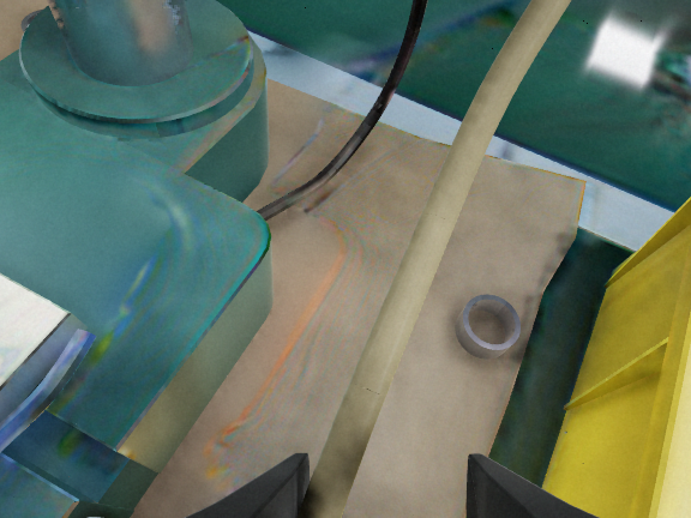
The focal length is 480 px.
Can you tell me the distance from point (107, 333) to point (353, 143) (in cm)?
12.5

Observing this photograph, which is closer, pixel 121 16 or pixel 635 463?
pixel 635 463

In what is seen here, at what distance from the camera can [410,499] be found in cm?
16.1

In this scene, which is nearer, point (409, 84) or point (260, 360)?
point (260, 360)

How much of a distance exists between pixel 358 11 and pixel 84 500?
0.32 m

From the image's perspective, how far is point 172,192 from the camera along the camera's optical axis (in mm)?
160

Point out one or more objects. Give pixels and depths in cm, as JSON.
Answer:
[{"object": "beige hose", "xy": [439, 226], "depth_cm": 9.1}, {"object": "cable", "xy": [400, 62], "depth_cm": 19.5}]

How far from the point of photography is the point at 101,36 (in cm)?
15.3

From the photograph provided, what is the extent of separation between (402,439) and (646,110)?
11.21 inches

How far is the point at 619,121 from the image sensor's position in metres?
0.30

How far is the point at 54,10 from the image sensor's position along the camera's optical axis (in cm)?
15.2

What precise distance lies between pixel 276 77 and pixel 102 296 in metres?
0.17

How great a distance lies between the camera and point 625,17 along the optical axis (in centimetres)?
36.8

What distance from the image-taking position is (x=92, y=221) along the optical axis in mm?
151

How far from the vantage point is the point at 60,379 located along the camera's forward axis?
0.402 feet

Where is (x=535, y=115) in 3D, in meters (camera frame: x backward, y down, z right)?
(-0.296, -0.091, 0.121)

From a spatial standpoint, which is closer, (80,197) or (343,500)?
(343,500)

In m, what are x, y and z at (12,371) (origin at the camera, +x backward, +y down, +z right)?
(-0.115, 0.026, -0.076)
